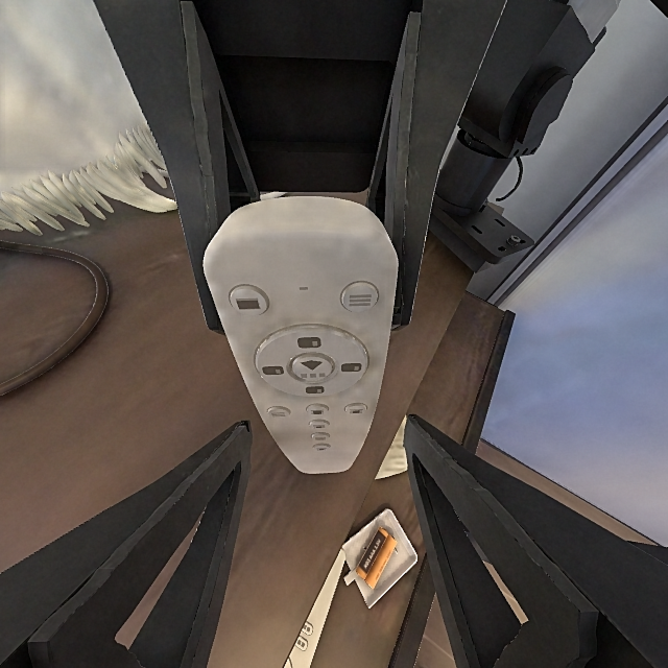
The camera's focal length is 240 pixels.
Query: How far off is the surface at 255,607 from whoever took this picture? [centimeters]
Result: roughly 13.4 cm
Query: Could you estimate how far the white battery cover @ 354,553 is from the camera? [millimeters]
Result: roughly 244 mm
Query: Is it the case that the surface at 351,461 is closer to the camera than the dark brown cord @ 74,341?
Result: yes
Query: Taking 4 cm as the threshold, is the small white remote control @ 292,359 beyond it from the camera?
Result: yes
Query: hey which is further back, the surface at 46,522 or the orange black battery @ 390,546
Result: the orange black battery @ 390,546
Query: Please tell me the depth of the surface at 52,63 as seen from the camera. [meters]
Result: roughly 0.185 m
